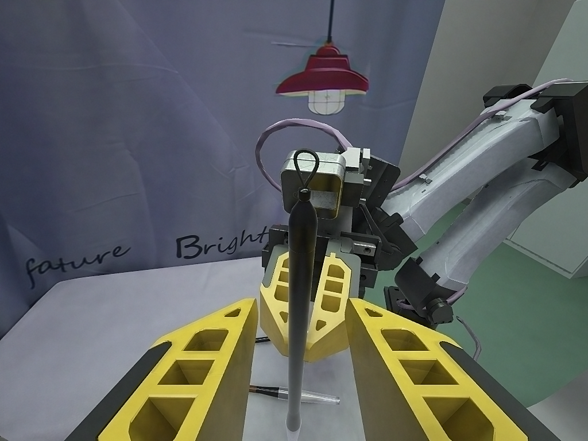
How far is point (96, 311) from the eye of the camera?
17.08 inches

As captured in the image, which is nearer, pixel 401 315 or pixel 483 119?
pixel 483 119

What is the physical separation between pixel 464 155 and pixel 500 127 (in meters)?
0.041

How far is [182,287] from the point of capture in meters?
0.495

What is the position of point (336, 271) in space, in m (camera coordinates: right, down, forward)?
(0.030, 0.036, 0.152)

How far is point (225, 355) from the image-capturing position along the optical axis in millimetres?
61

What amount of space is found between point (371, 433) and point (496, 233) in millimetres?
335

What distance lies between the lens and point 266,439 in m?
0.282

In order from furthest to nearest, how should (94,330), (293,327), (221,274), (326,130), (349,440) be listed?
(221,274), (94,330), (349,440), (326,130), (293,327)

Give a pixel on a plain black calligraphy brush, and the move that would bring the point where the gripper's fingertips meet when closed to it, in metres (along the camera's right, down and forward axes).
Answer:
(299, 224), offset (-0.002, -0.037, -0.030)

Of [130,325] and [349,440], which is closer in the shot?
[349,440]

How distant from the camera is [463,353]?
62 mm

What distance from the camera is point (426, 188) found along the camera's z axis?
0.252 m

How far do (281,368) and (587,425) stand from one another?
2.437 ft

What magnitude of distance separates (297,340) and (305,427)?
0.293 metres

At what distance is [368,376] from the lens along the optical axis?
0.234 ft

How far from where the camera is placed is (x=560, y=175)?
24.7 cm

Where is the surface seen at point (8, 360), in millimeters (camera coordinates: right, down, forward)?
(-464, 228, 350)
